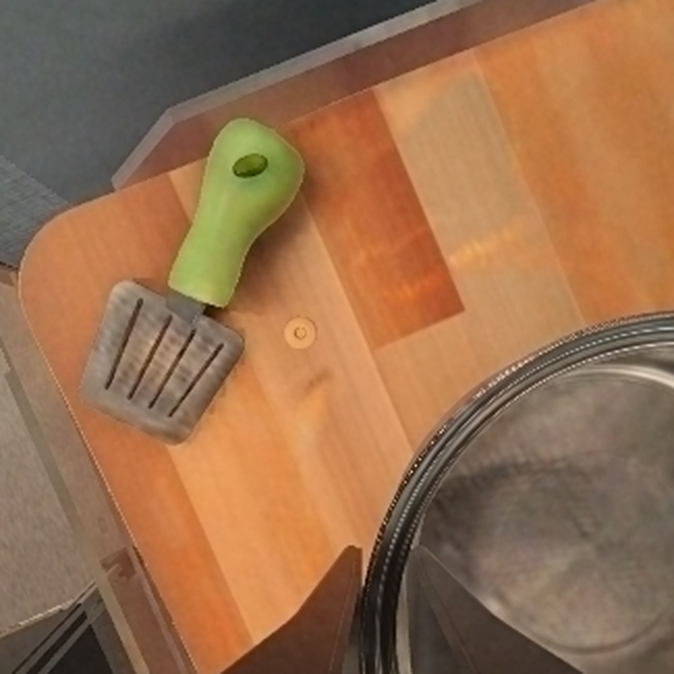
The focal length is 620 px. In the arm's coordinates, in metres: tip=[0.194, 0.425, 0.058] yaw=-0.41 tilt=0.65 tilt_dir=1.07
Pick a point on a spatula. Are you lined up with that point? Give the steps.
Spatula: at (235, 210)
Where the gripper would land if lowered straight down: (360, 489)
Offset right in the picture ≈ -0.032 m
Offset up in the picture ≈ 0.070 m
Picture right, in the arm's axes = (cos(yaw), sin(yaw)) = (cos(-0.41), sin(-0.41)) = (0.917, -0.399)
Picture up, in the arm's axes = (-sin(yaw), cos(yaw)) = (0.399, 0.917)
Move = offset right × picture right + offset up × picture up = -0.032 × (0.917, -0.399) + 0.070 × (0.399, 0.917) = (-0.001, 0.077) m
Goal = tip + move = (0.194, 0.425) + (-0.001, 0.077) = (0.193, 0.502) m
Distance to move = √((-0.001)² + 0.077²) = 0.077 m
Lined up (within 0.02 m)? 0.077 ≥ 0.02, so no
